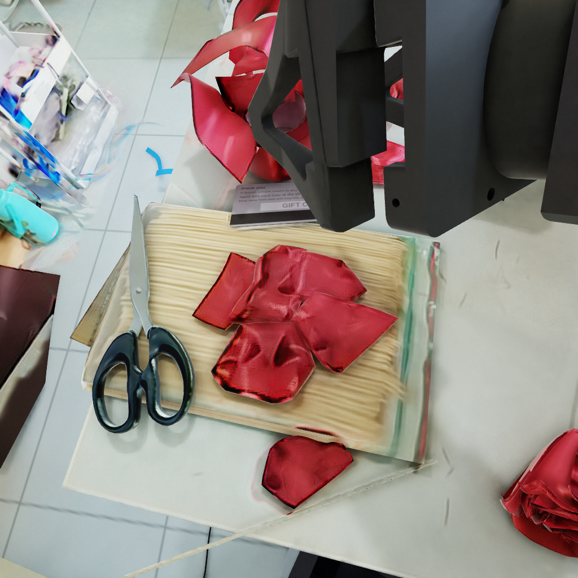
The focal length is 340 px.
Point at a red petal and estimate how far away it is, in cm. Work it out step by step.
Pixel: (290, 470)
Endpoints: (267, 490), (327, 442)
Size in pixels = sqrt((327 - 267)^2 + (490 - 442)^2) = 77 px
Real size ≈ 4.9 cm
Distance from the camera = focal length * real size / size in pixels = 340 * 4.9 / 77 = 21.6 cm
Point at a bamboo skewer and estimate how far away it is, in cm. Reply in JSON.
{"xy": [200, 548], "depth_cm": 22.0}
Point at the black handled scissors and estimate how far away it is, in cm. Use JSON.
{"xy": [138, 262], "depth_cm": 26.5}
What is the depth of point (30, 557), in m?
0.858
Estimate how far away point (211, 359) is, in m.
0.242
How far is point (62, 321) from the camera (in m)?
1.059
